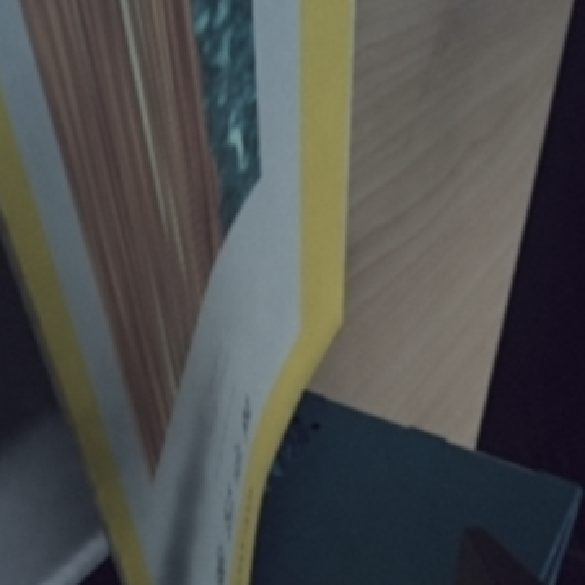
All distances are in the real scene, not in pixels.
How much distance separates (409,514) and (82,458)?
138mm

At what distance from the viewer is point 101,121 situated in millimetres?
83

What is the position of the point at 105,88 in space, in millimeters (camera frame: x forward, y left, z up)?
(84, 17, 18)

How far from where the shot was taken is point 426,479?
209 mm

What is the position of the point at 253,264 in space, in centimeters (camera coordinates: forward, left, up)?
(15.9, 0.7, 0.5)

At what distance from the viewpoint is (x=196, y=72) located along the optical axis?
0.391 feet

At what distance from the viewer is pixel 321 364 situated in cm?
27.4

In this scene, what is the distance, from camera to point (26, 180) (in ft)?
0.217

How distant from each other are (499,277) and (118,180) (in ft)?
1.316

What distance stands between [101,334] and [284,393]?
118 mm

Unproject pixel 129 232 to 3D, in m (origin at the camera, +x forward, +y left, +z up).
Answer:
(0.090, 0.016, 0.006)

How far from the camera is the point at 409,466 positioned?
213 mm

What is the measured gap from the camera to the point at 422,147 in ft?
0.981

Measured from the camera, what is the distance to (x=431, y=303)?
14.31 inches

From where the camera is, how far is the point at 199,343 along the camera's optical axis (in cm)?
12.2
